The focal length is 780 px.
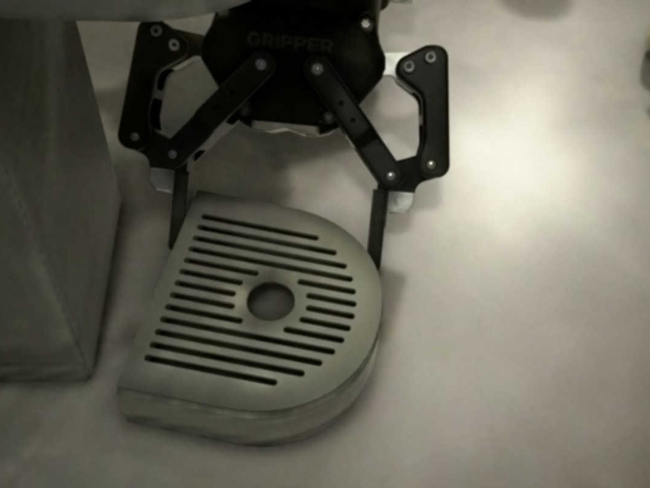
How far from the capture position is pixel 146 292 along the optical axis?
0.375m

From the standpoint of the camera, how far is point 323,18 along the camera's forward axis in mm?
350

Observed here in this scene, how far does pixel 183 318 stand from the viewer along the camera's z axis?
1.088ft

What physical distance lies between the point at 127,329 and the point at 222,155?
0.116 meters

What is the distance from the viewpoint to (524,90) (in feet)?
1.547

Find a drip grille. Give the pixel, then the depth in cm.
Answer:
(343, 362), 32.2 cm

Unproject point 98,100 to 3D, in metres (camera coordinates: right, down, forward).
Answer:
(-0.131, -0.082, 0.451)

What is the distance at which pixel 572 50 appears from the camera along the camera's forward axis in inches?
19.53

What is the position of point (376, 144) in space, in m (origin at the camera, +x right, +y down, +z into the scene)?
(0.023, -0.045, 0.353)

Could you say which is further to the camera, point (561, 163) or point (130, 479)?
point (561, 163)

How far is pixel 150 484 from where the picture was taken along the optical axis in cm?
32.0

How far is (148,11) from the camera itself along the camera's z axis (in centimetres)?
19.3

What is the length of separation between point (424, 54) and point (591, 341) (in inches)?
6.11

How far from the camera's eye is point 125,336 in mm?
360

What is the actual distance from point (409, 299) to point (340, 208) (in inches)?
2.56

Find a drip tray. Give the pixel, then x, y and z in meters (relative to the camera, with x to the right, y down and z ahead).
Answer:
(169,414), at (-0.064, 0.069, 0.319)

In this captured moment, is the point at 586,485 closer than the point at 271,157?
Yes

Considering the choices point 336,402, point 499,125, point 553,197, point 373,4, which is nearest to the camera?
point 336,402

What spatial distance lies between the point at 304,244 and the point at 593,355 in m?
0.144
